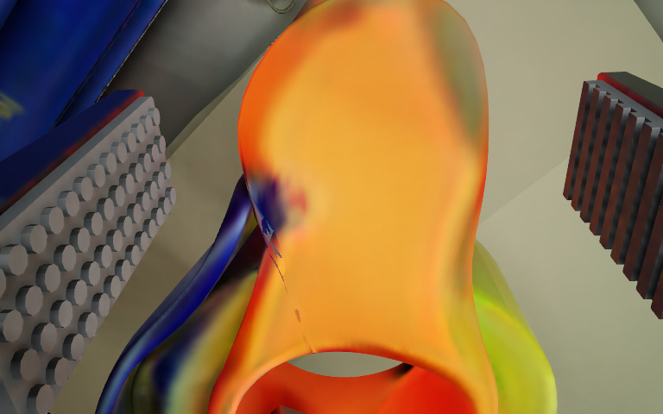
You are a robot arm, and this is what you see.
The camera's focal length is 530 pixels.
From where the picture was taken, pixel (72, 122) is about 7.9 centimetres away.
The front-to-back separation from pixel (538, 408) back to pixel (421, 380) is 4.6 centimetres.
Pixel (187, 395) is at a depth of 13.8 centimetres.
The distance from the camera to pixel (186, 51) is 24.6 centimetres.
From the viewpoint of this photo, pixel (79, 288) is 6.6 centimetres away.
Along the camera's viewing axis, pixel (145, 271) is 29.2 centimetres out.
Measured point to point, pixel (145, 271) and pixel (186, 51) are 12.2 centimetres apart.
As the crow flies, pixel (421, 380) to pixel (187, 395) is 9.1 centimetres.
